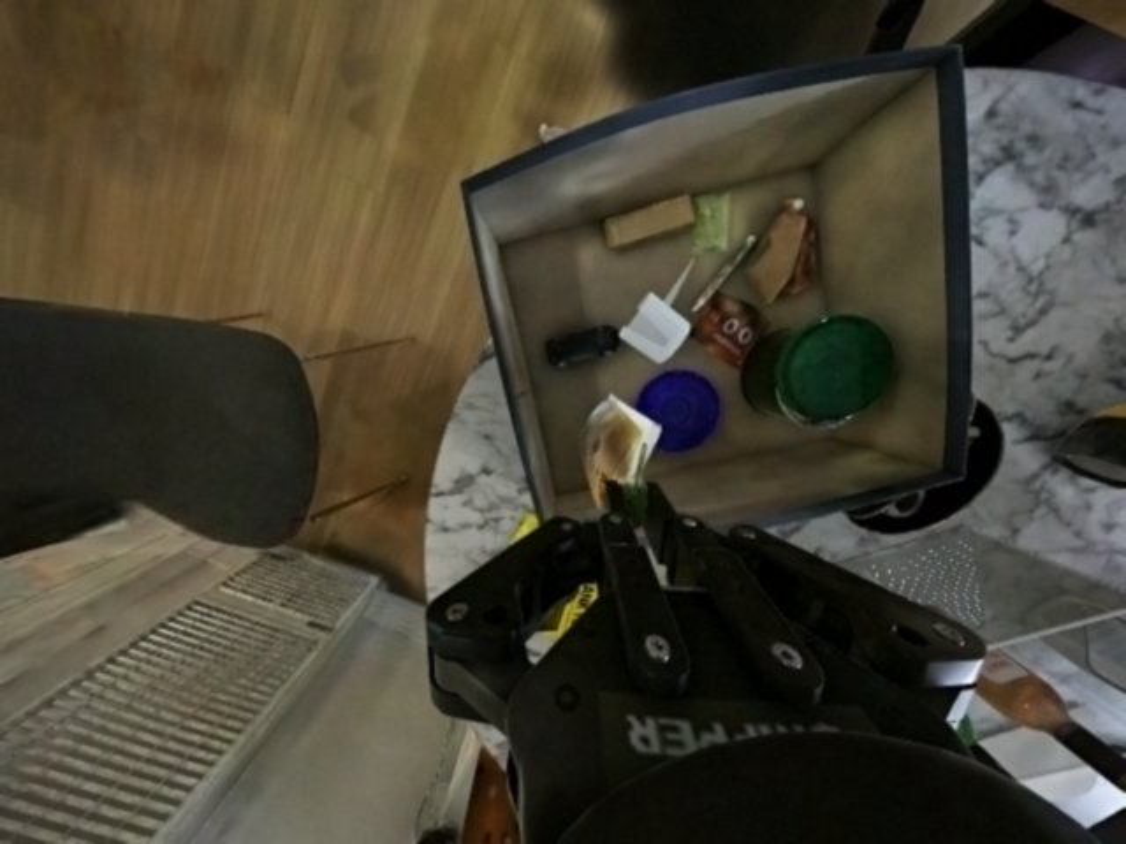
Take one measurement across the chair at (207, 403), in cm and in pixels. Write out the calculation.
Real size ≈ 44.5 cm
Endpoints: (207, 320), (207, 539)
Apparent size = 539 - 320 = 219 px
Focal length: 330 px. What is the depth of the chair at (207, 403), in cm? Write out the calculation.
Distance = focal length * real size / apparent size = 330 * 44.5 / 219 = 67.1 cm
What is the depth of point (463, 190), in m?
0.21
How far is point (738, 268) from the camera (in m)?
0.32
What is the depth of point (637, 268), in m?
0.32
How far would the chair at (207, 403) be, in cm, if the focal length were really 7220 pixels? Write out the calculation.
Distance = focal length * real size / apparent size = 7220 * 44.5 / 219 = 1467.1 cm
